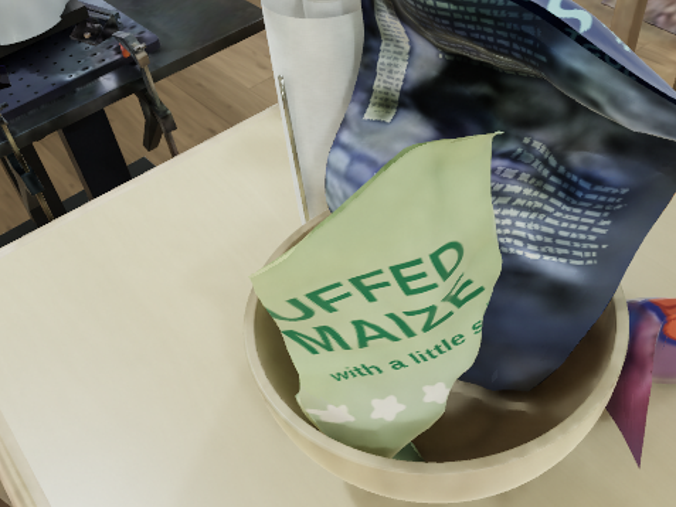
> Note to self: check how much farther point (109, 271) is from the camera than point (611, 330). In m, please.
Point (109, 271) is farther by 0.271 metres.
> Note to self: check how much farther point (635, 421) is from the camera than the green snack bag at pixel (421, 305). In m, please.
Point (635, 421) is farther by 0.101 metres.
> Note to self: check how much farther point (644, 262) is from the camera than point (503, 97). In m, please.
Point (644, 262) is farther by 0.213 metres.
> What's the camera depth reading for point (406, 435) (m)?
About 0.528 metres.
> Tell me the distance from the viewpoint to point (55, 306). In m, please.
Roughly 0.798 metres.
